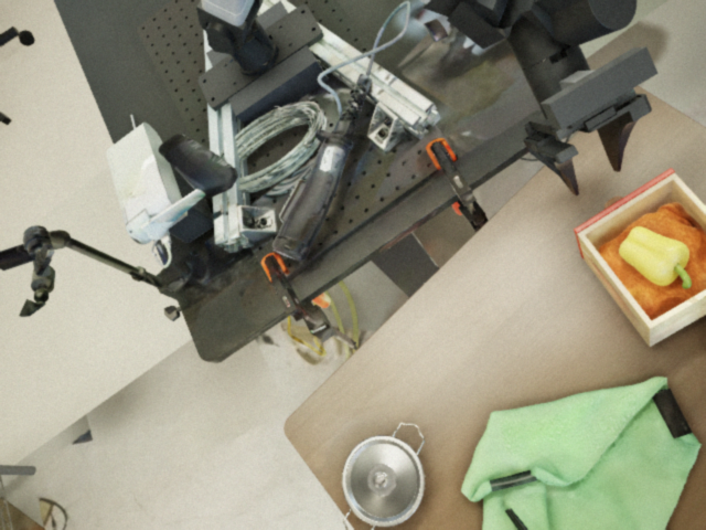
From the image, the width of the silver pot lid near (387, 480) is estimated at 9.8 cm.
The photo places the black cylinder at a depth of 80.4 cm.
